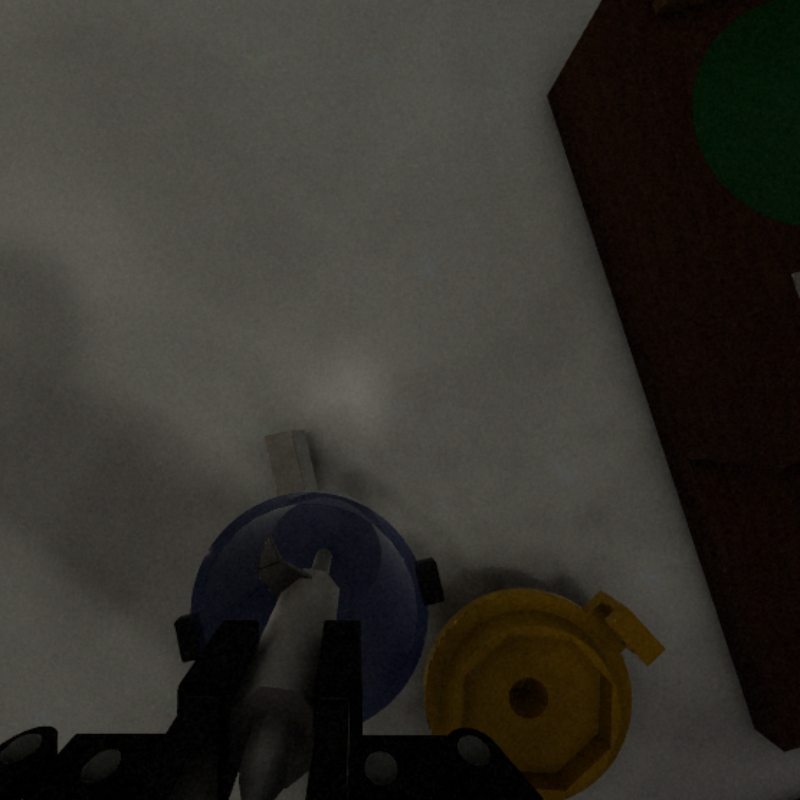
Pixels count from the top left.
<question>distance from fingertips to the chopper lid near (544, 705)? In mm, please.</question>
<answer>Approx. 102 mm.</answer>
